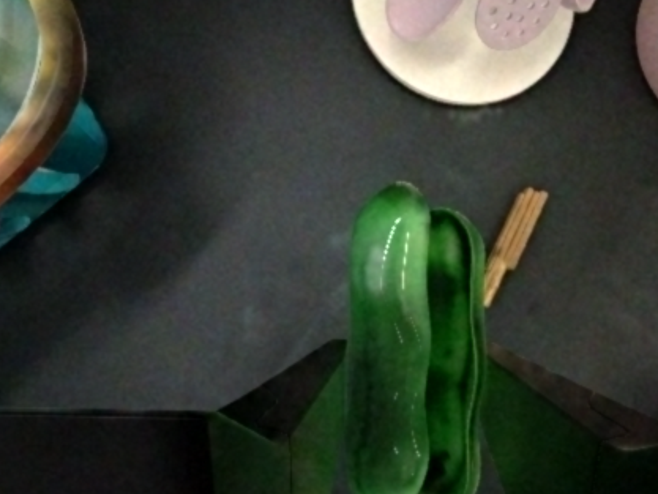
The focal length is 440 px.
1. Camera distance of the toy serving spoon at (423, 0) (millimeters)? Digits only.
206
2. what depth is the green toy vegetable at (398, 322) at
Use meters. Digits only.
0.093
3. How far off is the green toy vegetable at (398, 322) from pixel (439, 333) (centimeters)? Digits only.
2.0
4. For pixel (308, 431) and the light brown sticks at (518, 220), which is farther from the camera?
light brown sticks at (518, 220)
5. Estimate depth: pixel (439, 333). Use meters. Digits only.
0.108
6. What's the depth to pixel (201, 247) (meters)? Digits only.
0.241
